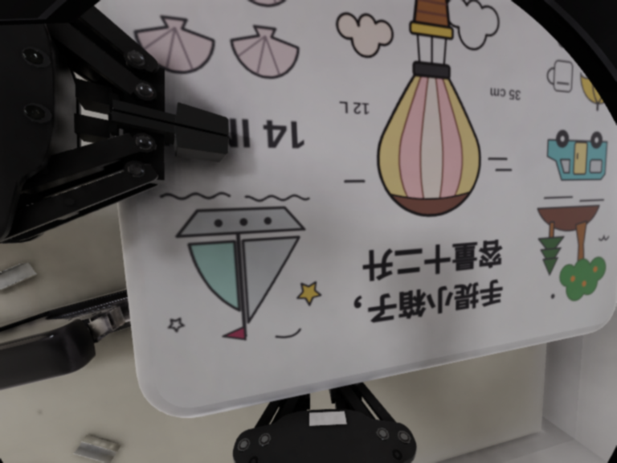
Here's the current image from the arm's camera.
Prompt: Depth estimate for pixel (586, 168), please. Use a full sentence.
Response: The depth of pixel (586, 168) is 6.1 inches.

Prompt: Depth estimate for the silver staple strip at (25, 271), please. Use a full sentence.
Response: The depth of the silver staple strip at (25, 271) is 7.2 inches.

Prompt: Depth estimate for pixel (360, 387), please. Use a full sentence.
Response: The depth of pixel (360, 387) is 5.6 inches.

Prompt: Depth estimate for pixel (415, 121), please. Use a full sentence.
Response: The depth of pixel (415, 121) is 4.9 inches.

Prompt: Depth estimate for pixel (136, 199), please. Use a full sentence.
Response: The depth of pixel (136, 199) is 3.9 inches.

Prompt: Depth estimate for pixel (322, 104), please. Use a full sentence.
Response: The depth of pixel (322, 104) is 4.4 inches.

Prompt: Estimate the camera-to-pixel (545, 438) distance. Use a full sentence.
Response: Pixel (545, 438) lies at roughly 12.4 inches from the camera.

